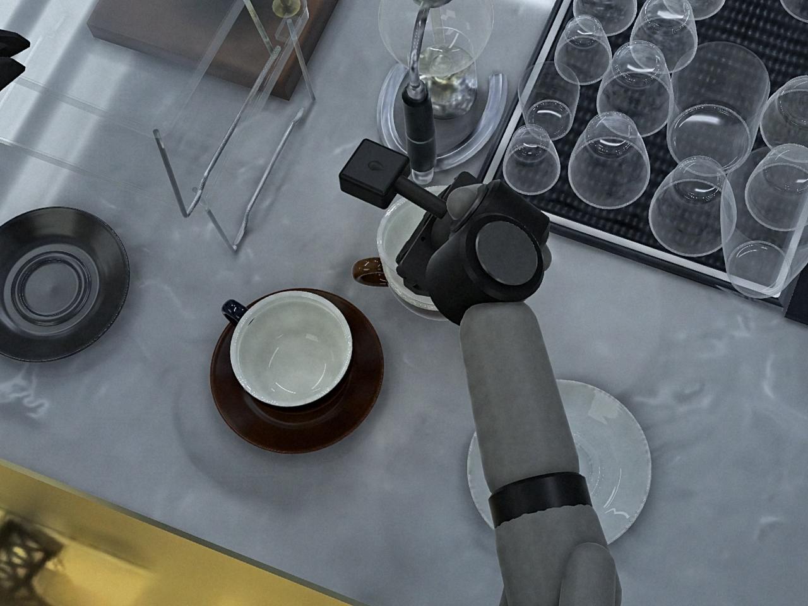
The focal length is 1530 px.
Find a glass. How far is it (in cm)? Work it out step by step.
Location: (521, 164)
Endpoints: (503, 159), (559, 159)
Size in pixels = 559 − 503 = 56 px
Real size ≈ 5.0 cm
Depth = focal length × real size / size in pixels = 1530 × 5.0 / 56 = 136.6 cm
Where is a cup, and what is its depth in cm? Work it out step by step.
Location: (310, 365)
Endpoints: (231, 361), (354, 344)
Size in pixels = √((354 − 231)² + (361 − 344)²) = 124 px
Real size ≈ 10.6 cm
Depth = focal length × real size / size in pixels = 1530 × 10.6 / 124 = 130.8 cm
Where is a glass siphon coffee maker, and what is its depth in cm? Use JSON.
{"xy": [457, 31], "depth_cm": 130.2}
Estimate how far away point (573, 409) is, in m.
1.320
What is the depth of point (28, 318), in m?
1.402
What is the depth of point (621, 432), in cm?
130.4
